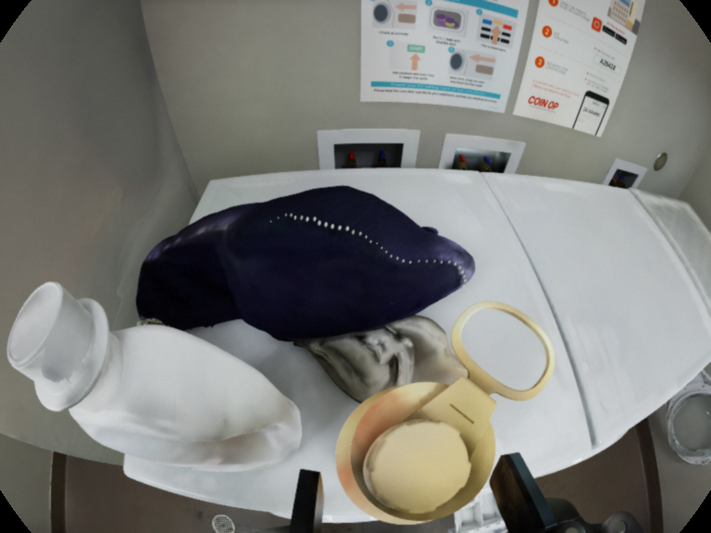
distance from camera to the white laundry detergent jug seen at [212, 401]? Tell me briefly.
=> The depth is 14.4 centimeters.
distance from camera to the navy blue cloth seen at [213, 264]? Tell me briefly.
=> The depth is 33.9 centimeters.
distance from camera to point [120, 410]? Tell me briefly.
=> The depth is 10.9 centimeters.
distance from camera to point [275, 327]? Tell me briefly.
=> The depth is 34.6 centimeters.
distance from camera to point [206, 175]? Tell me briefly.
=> The depth is 76.4 centimeters.
